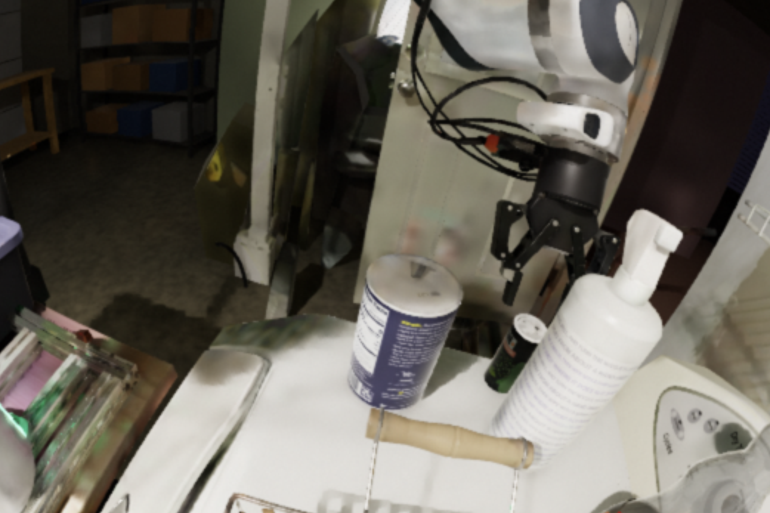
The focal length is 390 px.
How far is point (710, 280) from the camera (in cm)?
61.4
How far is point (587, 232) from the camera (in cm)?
35.6
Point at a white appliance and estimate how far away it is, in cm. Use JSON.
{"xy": [157, 464], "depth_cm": 33.3}
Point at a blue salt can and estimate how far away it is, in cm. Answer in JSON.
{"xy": [408, 337], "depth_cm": 31.7}
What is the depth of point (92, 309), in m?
1.543
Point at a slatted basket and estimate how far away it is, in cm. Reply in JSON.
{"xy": [390, 432], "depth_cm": 22.2}
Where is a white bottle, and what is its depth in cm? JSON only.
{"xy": [563, 402], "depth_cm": 27.6}
